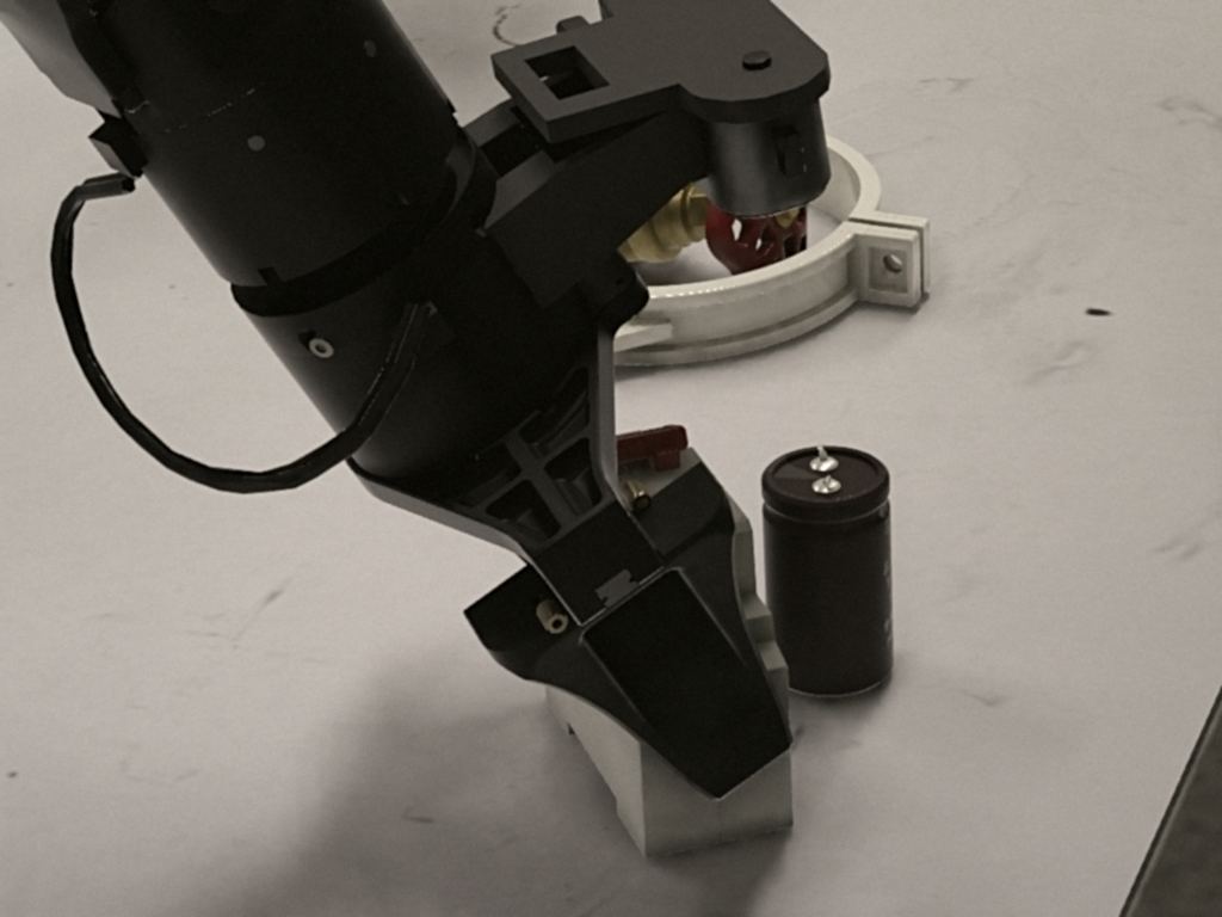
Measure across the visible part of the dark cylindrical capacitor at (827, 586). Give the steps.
True size ≈ 5.6 cm
Edge pixels: (824, 444), (831, 697)
Size in pixels = √((831 − 824)² + (697 − 444)²) = 253 px
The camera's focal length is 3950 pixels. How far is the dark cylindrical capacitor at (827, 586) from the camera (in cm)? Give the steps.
Distance = focal length × true size ÷ size in pixels = 3950 × 5.6 ÷ 253 = 87.4 cm
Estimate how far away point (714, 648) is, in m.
0.795
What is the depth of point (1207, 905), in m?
0.632
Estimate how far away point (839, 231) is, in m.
1.047
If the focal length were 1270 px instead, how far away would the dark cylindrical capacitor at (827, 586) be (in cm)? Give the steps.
Distance = focal length × true size ÷ size in pixels = 1270 × 5.6 ÷ 253 = 28.1 cm
